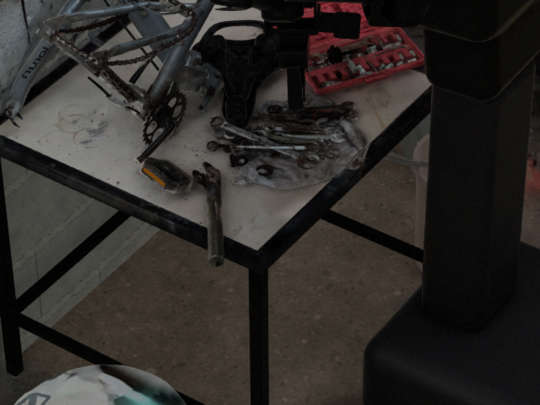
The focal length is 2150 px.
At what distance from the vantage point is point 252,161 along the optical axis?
399.6 centimetres

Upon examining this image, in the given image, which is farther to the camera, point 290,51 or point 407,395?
point 407,395

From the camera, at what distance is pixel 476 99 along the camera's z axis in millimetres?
3869

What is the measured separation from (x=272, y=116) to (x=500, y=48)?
0.52 metres

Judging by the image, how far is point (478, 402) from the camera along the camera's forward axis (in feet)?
13.45

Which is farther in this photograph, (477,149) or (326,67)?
(326,67)

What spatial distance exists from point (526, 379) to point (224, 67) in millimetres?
837

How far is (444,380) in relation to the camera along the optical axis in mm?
4136

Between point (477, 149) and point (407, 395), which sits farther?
point (407, 395)

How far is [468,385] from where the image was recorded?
411.7cm

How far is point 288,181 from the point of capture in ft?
12.96

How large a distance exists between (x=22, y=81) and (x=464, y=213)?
861 millimetres

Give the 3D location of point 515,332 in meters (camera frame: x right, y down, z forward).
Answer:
(0.481, 0.254, 4.222)

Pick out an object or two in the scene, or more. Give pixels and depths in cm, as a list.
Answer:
- dirty cloth [285,168]: 398.0 cm
- seat post [215,247]: 377.1 cm
- thin shiny wrench [258,148]: 400.7 cm

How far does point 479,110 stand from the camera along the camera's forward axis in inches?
152.55

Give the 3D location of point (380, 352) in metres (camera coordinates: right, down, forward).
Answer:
(0.216, 0.292, 4.197)

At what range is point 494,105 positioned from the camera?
386.6cm

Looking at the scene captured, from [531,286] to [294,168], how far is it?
638 mm
